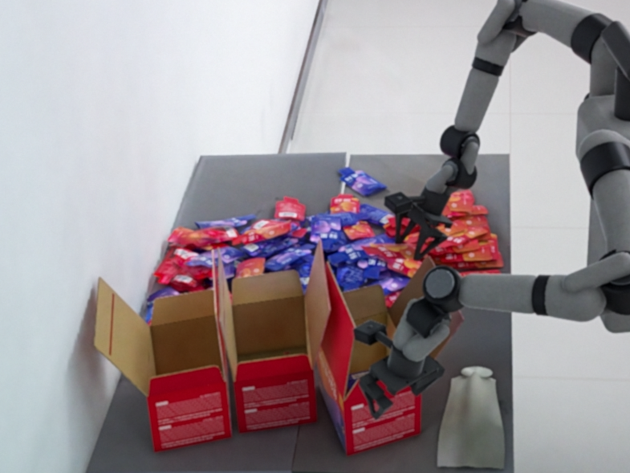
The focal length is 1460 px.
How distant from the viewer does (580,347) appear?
420.4cm

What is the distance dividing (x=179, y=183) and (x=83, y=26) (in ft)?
2.917

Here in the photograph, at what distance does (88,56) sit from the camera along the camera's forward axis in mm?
2697

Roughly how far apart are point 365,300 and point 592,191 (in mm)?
617

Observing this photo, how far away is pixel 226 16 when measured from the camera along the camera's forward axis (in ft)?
13.460

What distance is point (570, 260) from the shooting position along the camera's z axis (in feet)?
15.064

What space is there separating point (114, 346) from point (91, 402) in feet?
0.569

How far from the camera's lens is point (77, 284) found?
8.683 ft

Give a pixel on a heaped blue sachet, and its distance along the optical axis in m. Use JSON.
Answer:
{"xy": [277, 264], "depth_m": 3.155}

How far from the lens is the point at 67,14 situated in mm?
2559

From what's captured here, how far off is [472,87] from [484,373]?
1.824 ft

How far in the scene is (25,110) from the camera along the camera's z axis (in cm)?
233.2

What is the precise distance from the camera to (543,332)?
427.3 centimetres

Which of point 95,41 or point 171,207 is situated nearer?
point 95,41

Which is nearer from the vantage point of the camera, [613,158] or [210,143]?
[613,158]

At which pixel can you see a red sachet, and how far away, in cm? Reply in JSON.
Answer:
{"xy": [396, 251], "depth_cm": 294.4}

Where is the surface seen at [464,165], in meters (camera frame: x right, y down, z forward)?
(0.292, -0.140, 2.870)

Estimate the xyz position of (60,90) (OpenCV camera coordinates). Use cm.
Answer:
(-44.0, -25.3, 252.3)

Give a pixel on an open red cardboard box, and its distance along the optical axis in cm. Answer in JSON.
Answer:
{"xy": [166, 349], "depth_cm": 287.7}

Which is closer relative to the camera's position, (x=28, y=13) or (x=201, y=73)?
(x=28, y=13)
